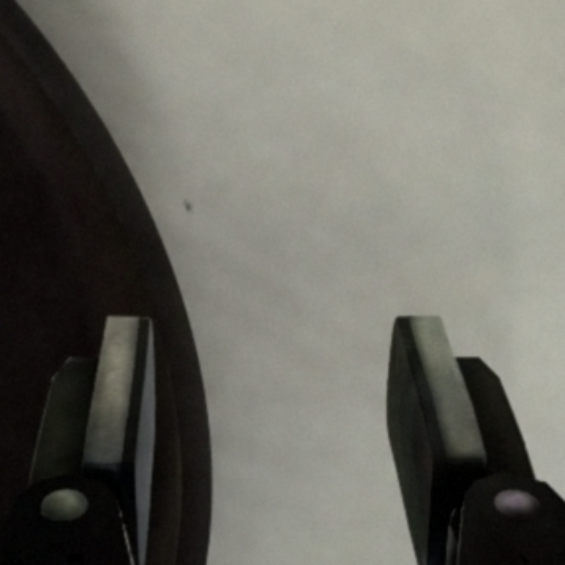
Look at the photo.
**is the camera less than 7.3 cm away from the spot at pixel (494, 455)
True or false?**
False.

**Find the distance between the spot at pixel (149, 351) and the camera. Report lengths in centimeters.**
Approx. 16.3 cm.

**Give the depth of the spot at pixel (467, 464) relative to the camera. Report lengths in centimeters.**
Approx. 14.2 cm.

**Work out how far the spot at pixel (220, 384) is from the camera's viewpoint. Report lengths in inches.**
Approx. 12.0 in.

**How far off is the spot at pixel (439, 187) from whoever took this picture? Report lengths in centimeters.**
Approx. 27.4 cm.

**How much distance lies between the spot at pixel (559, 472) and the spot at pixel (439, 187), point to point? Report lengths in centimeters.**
Approx. 8.2 cm.

